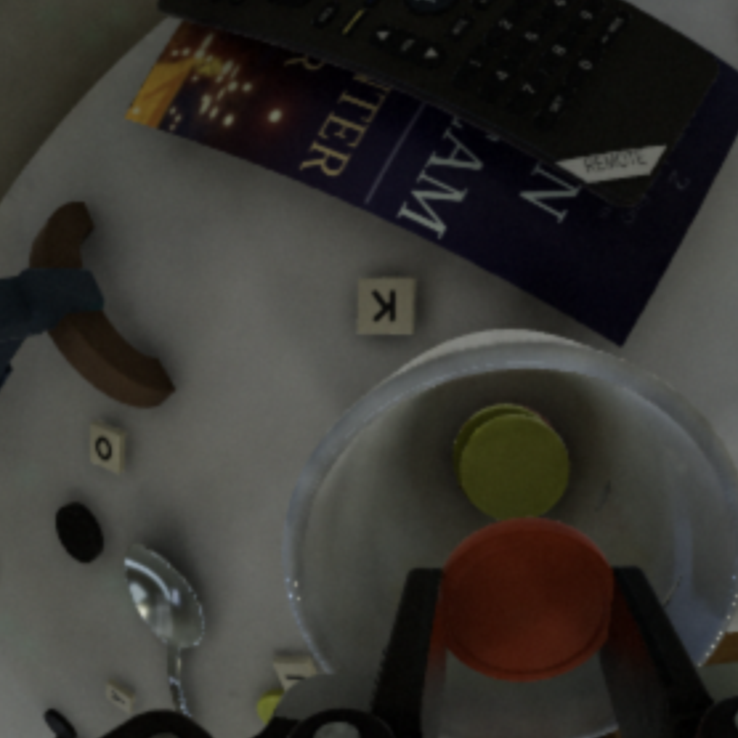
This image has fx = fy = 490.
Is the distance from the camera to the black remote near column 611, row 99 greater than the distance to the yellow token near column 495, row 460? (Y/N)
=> N
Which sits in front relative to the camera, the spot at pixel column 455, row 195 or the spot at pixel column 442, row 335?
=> the spot at pixel column 455, row 195
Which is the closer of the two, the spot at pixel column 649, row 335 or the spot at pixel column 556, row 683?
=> the spot at pixel column 556, row 683
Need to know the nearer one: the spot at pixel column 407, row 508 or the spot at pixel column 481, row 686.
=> the spot at pixel column 481, row 686
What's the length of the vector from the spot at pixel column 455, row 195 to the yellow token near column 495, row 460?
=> 7.8 centimeters
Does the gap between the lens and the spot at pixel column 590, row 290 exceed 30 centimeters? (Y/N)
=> N
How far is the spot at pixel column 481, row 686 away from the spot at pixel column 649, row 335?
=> 12.6 centimeters
